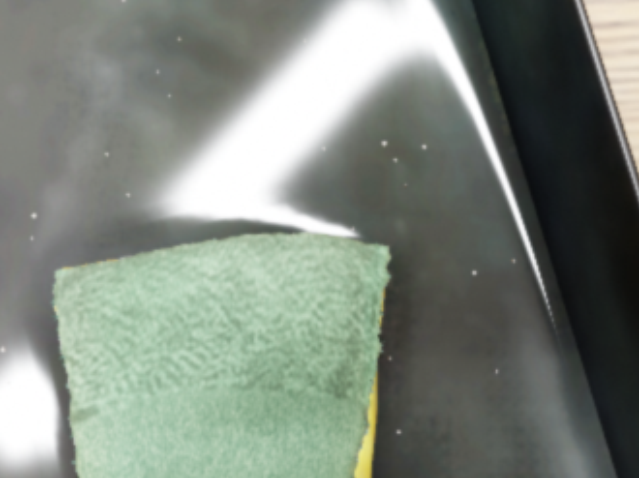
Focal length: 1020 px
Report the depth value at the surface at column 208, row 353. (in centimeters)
~16.7 cm
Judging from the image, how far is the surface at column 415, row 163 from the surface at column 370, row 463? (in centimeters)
~5.6 cm
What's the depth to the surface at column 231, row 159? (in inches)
~7.6 in
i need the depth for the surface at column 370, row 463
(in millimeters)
~185 mm
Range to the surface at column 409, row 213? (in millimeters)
~194 mm
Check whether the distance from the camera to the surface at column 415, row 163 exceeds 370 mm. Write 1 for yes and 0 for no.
0
